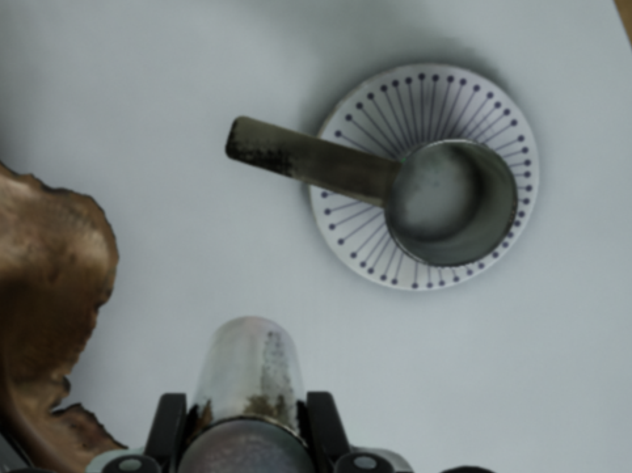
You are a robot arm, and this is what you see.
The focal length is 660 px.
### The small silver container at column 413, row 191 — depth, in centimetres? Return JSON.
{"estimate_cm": 29.9}

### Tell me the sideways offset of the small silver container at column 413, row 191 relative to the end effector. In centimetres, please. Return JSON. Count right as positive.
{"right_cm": 7.7}

